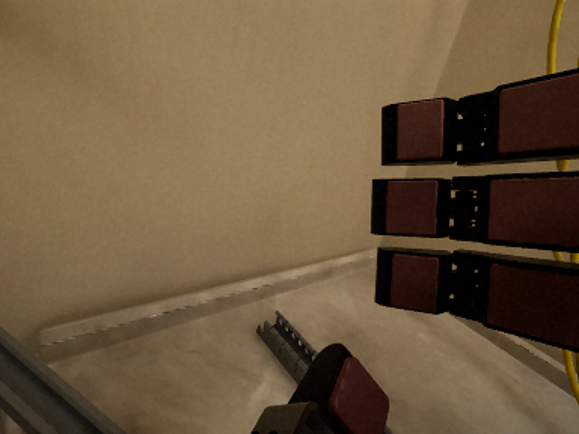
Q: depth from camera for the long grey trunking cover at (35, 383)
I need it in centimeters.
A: Roughly 17.6 cm
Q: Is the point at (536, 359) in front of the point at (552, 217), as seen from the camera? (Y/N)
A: N
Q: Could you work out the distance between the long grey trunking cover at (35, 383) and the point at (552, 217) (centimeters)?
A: Roughly 26.1 cm
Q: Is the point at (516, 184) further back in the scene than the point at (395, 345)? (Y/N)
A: N
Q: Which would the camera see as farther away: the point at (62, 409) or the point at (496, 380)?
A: The point at (496, 380)
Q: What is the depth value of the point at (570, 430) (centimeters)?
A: Roughly 29.7 cm
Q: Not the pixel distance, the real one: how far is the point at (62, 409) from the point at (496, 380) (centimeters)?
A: Roughly 39.5 cm
